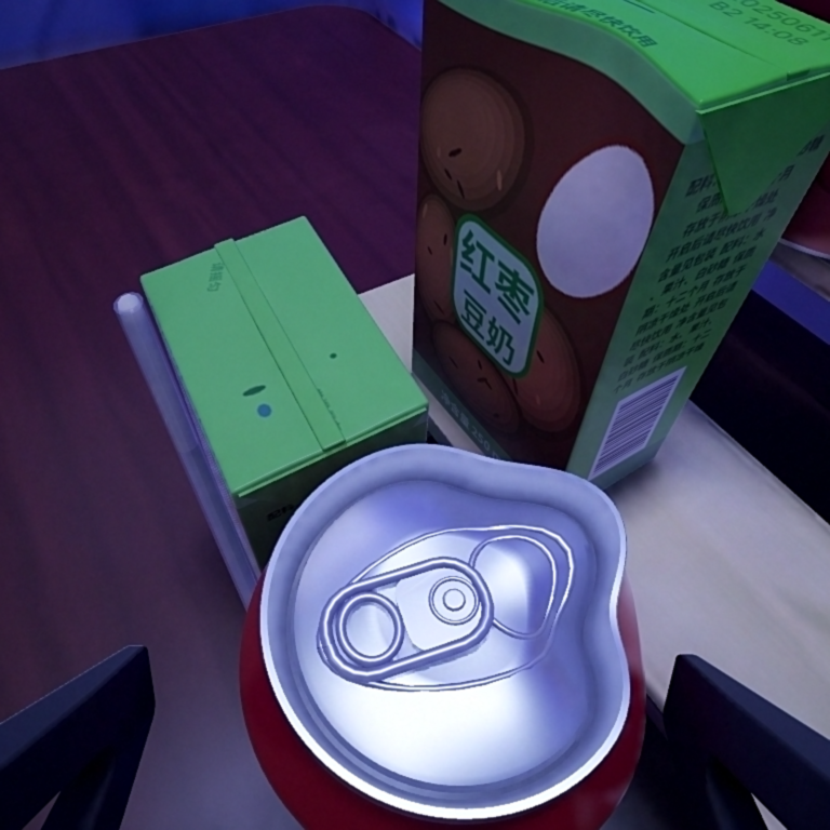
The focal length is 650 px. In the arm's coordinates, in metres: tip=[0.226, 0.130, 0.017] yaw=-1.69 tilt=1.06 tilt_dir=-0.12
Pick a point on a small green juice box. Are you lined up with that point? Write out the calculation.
Small green juice box: at (243, 378)
Going straight down, the gripper lands at: (402, 774)
Gap right in the picture ≈ -0.034 m
Gap up in the picture ≈ 0.052 m
Picture right, in the arm's axes = (cos(yaw), sin(yaw)) = (cos(-1.69), sin(-1.69)) = (-0.119, -0.993)
Picture up, in the arm's axes = (-sin(yaw), cos(yaw)) = (0.993, -0.119)
Move = gap right × picture right + gap up × picture up = -0.034 × (-0.119, -0.993) + 0.052 × (0.993, -0.119) = (0.056, 0.028) m
New position = tip + move = (0.226, 0.130) + (0.056, 0.028) = (0.282, 0.158) m
Distance to move = √(0.056² + 0.028²) = 0.063 m
Lined up (within 0.02 m)? 0.063 ≥ 0.02, so no
